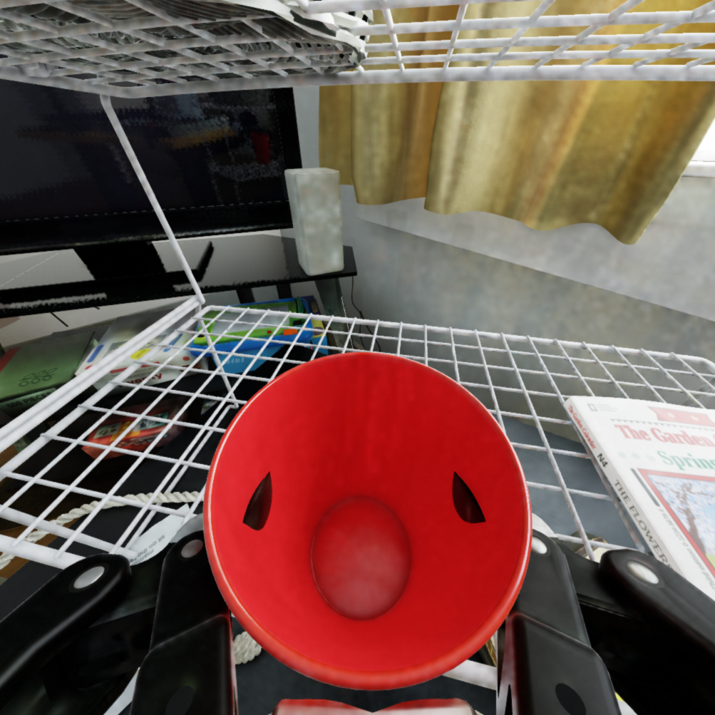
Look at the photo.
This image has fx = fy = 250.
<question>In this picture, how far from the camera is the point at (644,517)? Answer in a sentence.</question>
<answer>The distance between the lens and the point at (644,517) is 14 cm.</answer>
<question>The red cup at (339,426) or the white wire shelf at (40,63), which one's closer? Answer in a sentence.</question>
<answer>Of the white wire shelf at (40,63) and the red cup at (339,426), the camera is closer to the red cup.</answer>
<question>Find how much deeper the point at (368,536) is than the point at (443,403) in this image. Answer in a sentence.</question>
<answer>From the camera, the point at (368,536) is more distant than the point at (443,403) by 4 cm.</answer>
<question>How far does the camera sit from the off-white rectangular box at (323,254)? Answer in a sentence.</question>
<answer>The z-distance from the camera to the off-white rectangular box at (323,254) is 61 cm.</answer>
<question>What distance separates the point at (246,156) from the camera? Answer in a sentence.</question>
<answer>Seen from the camera, the point at (246,156) lies at a depth of 58 cm.</answer>
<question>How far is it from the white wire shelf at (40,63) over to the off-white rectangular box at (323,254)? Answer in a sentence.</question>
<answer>The distance of the white wire shelf at (40,63) from the off-white rectangular box at (323,254) is about 48 cm.</answer>
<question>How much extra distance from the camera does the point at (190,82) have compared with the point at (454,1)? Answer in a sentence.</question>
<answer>In this image, the point at (190,82) is behind the point at (454,1) by roughly 11 cm.</answer>
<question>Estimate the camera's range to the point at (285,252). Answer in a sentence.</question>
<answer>From where the picture was taken, the point at (285,252) is about 77 cm away.</answer>
